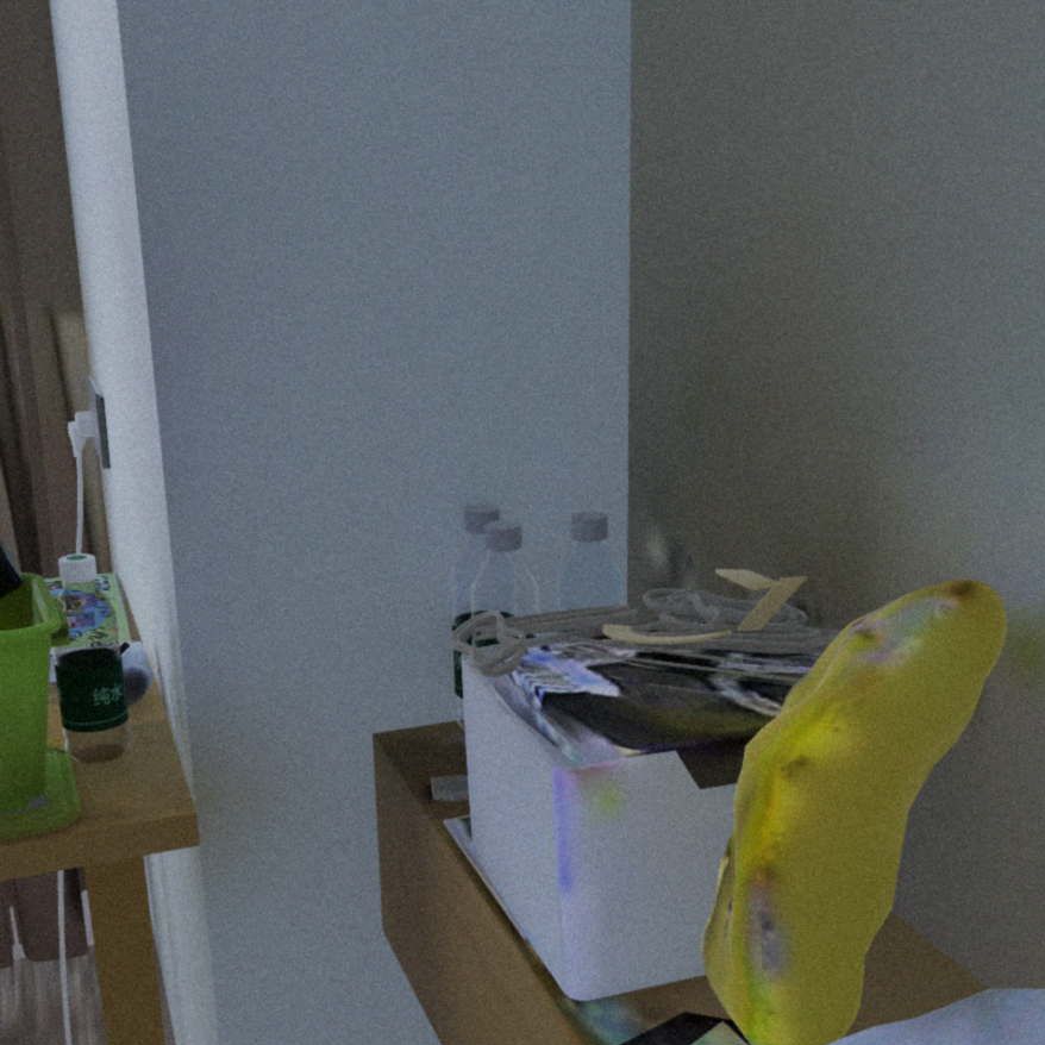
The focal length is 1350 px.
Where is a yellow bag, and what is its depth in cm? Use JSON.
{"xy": [867, 745], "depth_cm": 65.3}
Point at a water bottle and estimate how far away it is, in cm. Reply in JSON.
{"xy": [76, 676], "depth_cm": 118.1}
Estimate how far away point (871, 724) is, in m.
0.654
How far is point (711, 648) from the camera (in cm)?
89.9
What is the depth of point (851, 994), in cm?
68.2
